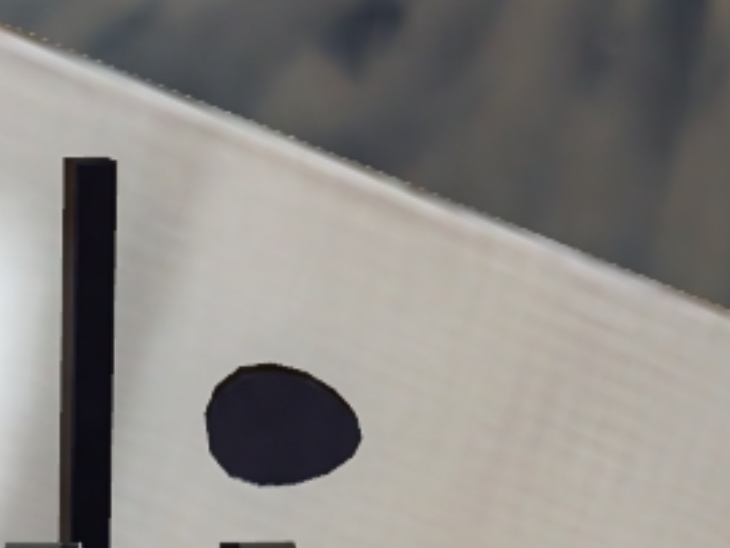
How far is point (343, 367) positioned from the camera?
0.570 feet

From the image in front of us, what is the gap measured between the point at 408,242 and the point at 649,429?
3.3 centimetres

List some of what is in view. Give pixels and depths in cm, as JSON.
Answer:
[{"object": "long dark blue strip", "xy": [93, 280], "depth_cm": 16.3}]

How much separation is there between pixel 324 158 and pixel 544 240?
0.079ft

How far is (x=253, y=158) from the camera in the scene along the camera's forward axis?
16.8cm

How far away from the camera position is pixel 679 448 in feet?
0.592

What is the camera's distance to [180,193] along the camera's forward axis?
16.8 centimetres

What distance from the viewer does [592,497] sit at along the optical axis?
180 mm

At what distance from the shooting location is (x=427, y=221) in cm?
17.2

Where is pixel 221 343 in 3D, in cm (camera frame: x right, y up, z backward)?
(-1.5, -0.7, -17.1)

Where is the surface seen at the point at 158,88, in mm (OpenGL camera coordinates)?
(-20, 18, -165)

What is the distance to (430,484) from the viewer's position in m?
0.177

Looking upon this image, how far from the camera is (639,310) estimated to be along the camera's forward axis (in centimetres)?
17.7
